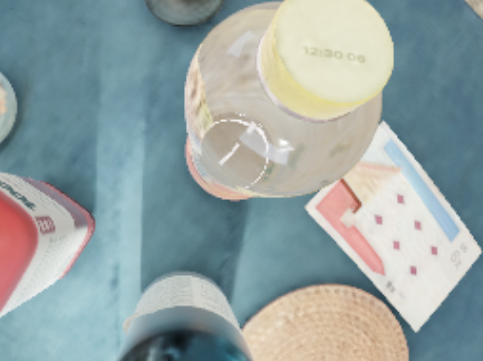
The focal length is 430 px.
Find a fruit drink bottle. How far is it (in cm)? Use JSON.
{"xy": [234, 137], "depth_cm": 12.2}
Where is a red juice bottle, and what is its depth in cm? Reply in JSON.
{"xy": [35, 240], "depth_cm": 17.1}
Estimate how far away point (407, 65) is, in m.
0.30
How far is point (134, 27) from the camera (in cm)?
29.7
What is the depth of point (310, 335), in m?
0.30
